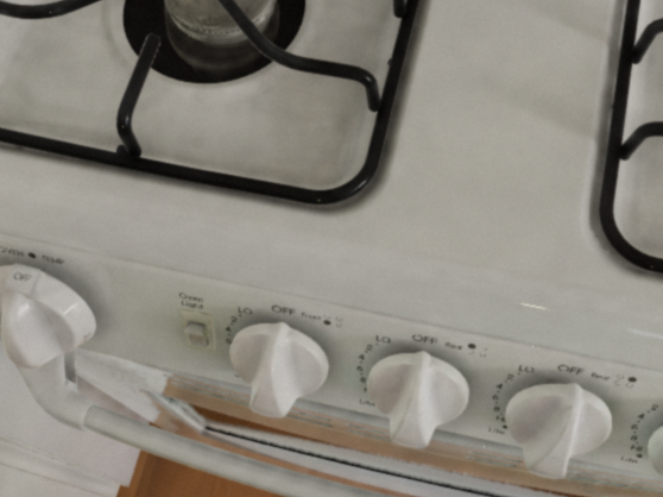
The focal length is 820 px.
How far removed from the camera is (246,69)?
47.5 centimetres

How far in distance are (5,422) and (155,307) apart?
0.473 m

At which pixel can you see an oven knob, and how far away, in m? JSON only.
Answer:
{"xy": [51, 327], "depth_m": 0.430}

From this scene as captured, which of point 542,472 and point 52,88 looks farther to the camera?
point 52,88

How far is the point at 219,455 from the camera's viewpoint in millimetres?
500

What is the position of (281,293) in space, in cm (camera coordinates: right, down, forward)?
(-2.4, 2.1, 39.9)

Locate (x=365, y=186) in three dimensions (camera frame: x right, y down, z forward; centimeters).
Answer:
(1.6, -3.0, 38.9)

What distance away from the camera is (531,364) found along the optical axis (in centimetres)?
38.9

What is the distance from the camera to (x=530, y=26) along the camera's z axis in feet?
1.357

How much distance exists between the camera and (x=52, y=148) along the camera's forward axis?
406 mm

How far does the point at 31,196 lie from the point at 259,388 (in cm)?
14.2

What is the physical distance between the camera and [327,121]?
42.9 centimetres

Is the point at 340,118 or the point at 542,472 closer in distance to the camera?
the point at 542,472

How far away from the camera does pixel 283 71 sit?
0.441 m

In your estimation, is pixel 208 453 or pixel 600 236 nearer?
pixel 600 236

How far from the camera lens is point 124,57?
45.0 centimetres

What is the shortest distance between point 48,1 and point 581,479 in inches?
16.83

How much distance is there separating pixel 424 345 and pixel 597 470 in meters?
0.155
